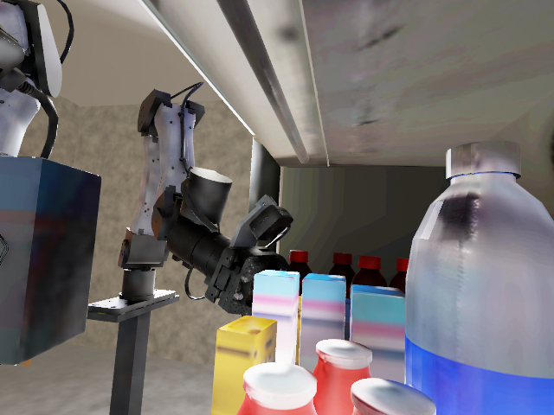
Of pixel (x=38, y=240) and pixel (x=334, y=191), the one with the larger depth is pixel (x=334, y=191).
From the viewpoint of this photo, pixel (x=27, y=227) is 11.7 centimetres away.
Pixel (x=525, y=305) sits 10.9 centimetres from the camera.
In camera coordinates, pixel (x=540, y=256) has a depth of 11.3 centimetres.
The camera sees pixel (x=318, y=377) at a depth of 14.9 centimetres.
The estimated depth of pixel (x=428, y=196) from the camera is 48.2 centimetres.
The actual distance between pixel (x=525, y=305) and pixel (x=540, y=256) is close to 1.9 centimetres.
